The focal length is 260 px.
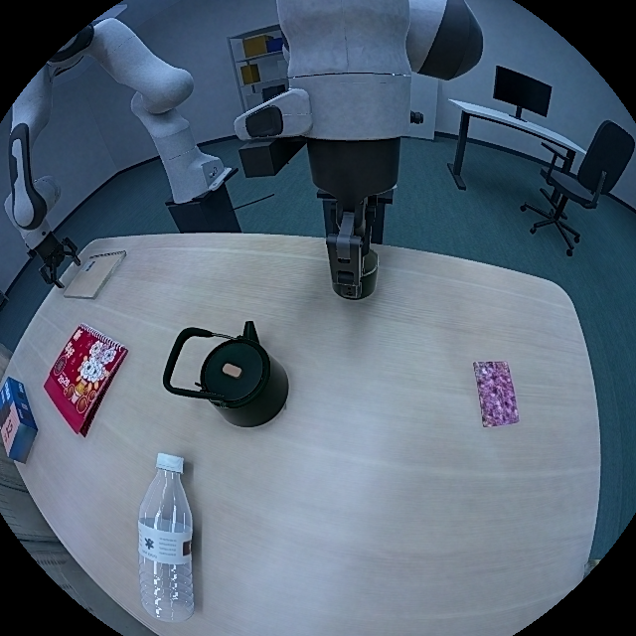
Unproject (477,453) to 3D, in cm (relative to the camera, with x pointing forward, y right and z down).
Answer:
(21.8, 17.6, 15.0)

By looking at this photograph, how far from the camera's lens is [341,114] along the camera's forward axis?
0.122 metres

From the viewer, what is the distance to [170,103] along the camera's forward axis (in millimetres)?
385

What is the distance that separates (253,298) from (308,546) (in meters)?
0.334

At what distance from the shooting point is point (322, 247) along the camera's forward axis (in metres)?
0.432

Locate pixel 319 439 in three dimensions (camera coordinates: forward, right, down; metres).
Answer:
(0.254, 0.002, 0.130)

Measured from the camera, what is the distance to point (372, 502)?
0.684 feet

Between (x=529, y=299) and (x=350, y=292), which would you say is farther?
(x=529, y=299)

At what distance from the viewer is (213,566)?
0.169 metres

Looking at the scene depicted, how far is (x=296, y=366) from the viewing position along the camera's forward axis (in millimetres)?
309

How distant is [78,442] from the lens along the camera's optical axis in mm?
252

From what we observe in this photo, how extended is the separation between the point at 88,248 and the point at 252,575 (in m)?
0.994

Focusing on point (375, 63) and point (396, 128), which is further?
point (396, 128)

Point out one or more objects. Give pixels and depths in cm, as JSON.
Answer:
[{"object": "brown spiral notebook", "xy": [96, 267], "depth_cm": 50.3}, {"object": "purple patterned card", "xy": [503, 397], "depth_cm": 24.7}, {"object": "black container", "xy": [273, 392], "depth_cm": 25.1}, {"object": "clear plastic bottle", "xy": [168, 524], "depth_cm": 16.0}, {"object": "red calendar", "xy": [90, 366], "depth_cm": 31.9}]

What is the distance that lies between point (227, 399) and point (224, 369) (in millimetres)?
32

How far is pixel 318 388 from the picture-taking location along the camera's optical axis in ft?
0.950

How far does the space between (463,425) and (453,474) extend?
5.7 cm
